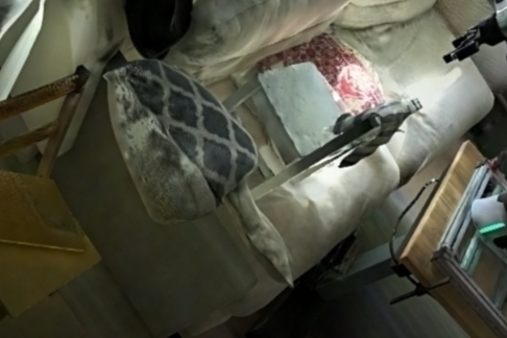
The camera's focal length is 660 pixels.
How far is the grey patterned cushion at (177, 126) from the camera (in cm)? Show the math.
Physical size ≈ 39.0 cm
Opposite edges: (147, 59), (215, 209)
Size in pixels = √((215 - 147)² + (209 - 59)²) = 165 px
Distance = focal length × physical size / size in pixels = 660 × 39.0 / 165 = 156.0 cm
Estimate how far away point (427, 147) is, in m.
2.66
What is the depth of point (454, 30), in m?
3.21
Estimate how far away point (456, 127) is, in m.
2.80
